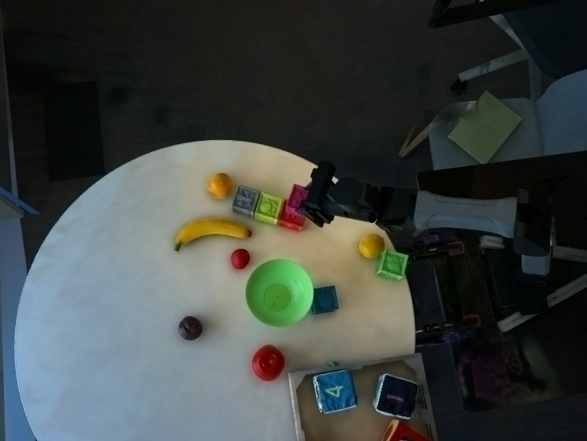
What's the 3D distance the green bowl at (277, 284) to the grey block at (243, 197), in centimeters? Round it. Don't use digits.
Twenty-two centimetres.
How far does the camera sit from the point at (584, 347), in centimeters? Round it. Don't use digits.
One hundred fifty-four centimetres.
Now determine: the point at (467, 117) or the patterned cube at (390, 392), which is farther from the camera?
The point at (467, 117).
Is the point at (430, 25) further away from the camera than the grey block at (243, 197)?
No.
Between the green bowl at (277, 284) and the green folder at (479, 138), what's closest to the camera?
The green bowl.
